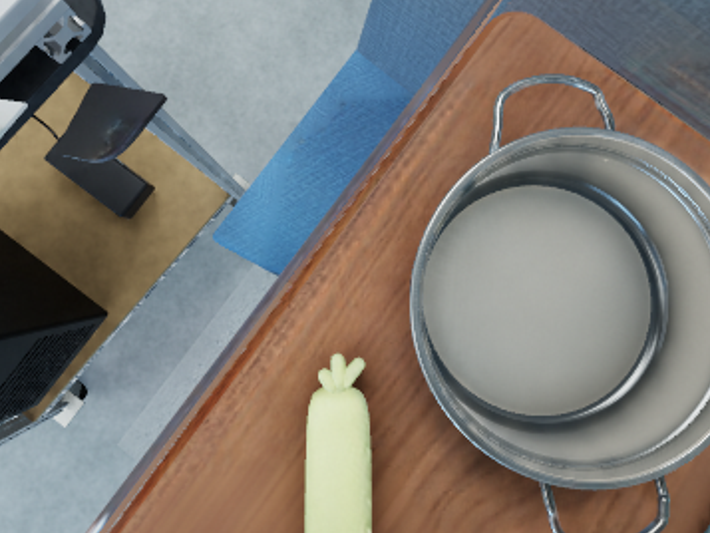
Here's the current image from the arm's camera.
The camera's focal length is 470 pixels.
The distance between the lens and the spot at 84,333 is 61.0 cm.
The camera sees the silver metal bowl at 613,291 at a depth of 16.8 cm.
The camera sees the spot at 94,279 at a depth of 65.4 cm.
